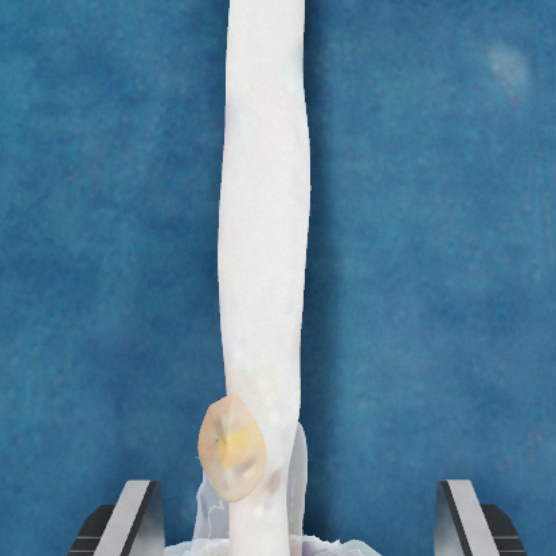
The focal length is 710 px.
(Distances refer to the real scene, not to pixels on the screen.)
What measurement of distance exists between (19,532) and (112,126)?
4.69 inches

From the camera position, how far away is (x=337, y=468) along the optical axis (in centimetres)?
19.9

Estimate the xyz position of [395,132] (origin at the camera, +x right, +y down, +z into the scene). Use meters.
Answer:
(0.037, -0.046, 0.217)

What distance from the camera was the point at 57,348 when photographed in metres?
0.208

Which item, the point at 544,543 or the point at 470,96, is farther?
the point at 470,96

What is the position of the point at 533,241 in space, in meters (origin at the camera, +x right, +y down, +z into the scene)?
(0.077, -0.011, 0.209)

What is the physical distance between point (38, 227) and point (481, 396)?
14.0 cm

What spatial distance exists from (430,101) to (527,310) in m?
0.071

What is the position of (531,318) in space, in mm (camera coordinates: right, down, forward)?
(74, 12, 205)

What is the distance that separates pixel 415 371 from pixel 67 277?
0.105 metres

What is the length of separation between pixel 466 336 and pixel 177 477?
91 mm

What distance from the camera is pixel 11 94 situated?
22.3 cm

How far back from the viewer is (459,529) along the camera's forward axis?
0.461 feet

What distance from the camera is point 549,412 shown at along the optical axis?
0.200m

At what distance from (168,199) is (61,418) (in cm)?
7.0

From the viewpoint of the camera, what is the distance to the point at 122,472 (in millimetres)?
201

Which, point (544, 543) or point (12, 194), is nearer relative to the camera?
point (544, 543)

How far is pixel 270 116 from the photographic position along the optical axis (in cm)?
18.2

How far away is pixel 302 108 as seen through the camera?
185mm

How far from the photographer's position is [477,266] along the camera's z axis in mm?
208
